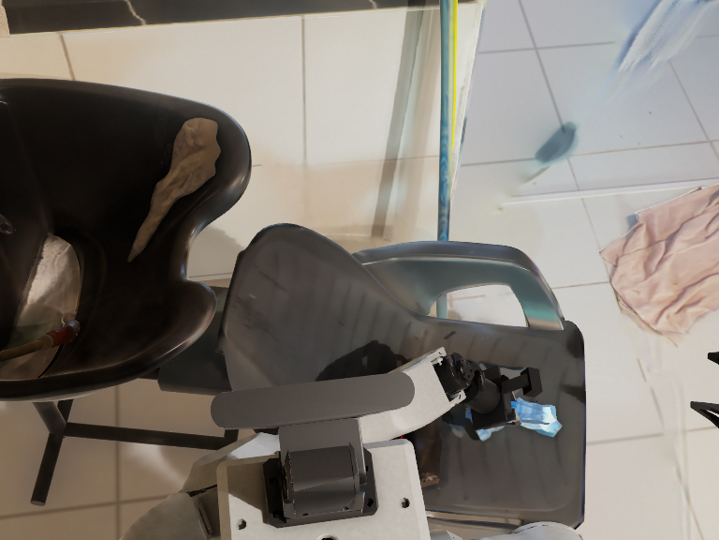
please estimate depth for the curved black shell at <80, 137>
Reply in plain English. The camera is 1.60 m from the curved black shell at <80, 137>.
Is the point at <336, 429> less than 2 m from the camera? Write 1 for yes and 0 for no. 1
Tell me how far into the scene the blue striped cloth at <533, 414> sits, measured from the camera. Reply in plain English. Looks like 1.67 m.
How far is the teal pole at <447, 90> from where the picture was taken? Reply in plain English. 1.69 m.
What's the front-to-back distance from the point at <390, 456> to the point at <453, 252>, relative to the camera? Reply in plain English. 0.89 m farther.
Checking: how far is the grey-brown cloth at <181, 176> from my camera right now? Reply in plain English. 1.51 m or so.
